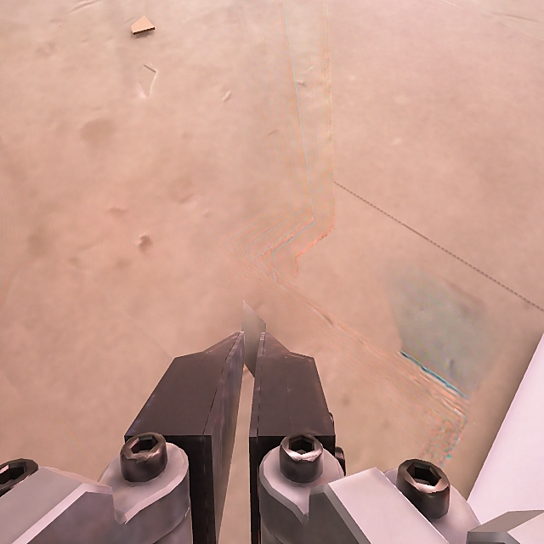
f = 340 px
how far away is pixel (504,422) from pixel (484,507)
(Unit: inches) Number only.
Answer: 1.4
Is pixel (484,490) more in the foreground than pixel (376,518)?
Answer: No
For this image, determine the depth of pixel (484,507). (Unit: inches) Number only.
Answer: 4.7
